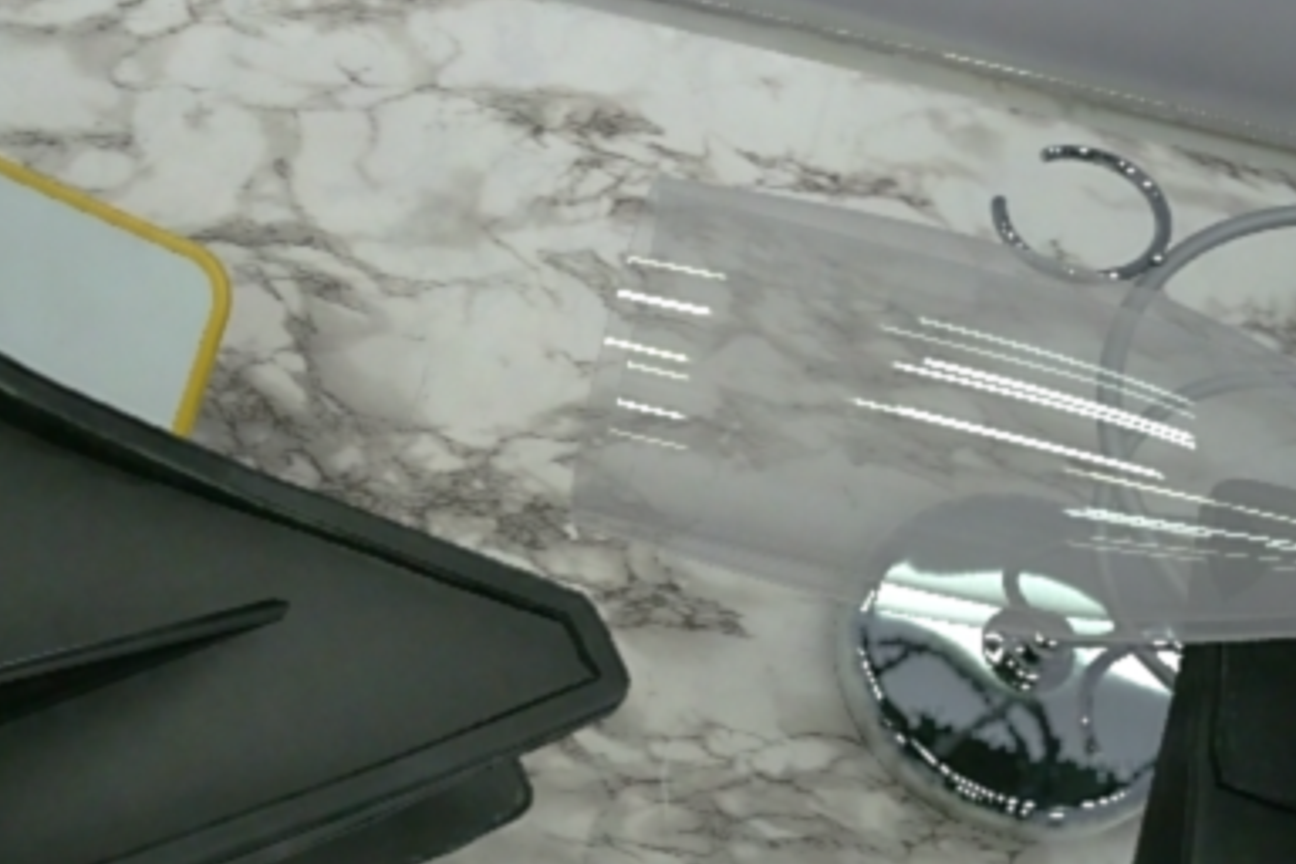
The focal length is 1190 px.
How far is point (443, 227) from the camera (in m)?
0.619
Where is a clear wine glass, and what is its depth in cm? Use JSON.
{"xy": [794, 467], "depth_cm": 15.2}
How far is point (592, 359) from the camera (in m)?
0.585
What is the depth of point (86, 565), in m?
0.122
